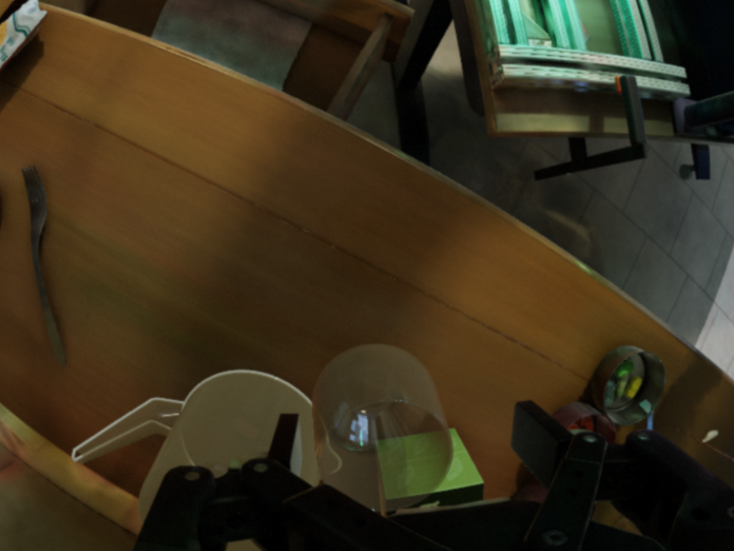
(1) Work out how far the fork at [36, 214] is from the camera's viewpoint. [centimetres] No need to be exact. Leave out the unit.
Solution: 27
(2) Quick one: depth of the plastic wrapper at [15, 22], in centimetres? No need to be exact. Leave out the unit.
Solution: 22
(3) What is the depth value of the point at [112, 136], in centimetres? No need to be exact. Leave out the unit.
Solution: 28
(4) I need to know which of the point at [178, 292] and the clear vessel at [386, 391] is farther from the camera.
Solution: point at [178, 292]
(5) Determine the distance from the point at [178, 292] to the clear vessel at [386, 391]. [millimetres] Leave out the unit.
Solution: 185
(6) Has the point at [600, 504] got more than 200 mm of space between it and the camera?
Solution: Yes
